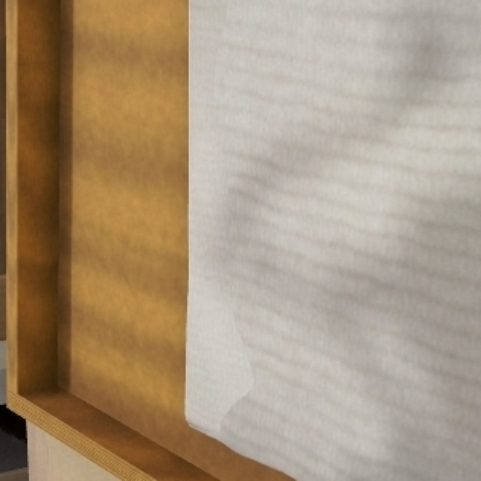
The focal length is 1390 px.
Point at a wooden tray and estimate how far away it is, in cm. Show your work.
Position in the image: (23, 169)
Edges: (6, 120), (59, 120)
Size in pixels = 59 - 6 = 53 px
True size ≈ 1.9 cm
Depth = focal length * true size / size in pixels = 1390 * 1.9 / 53 = 49.8 cm
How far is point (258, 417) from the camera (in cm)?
41.6
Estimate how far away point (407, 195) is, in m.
0.350
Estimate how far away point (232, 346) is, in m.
0.424
